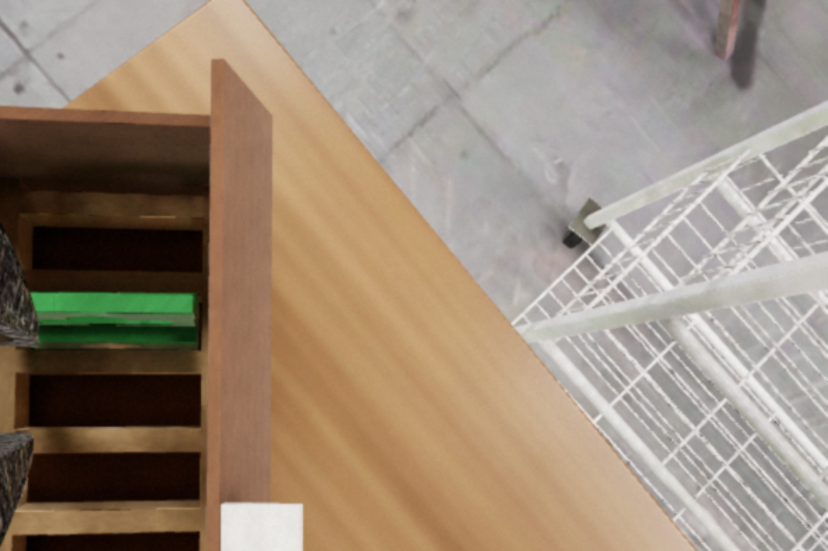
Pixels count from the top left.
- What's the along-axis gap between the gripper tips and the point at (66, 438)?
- 17.2 cm.
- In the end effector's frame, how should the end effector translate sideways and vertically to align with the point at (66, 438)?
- 6.2 cm to the left, 1.7 cm down.
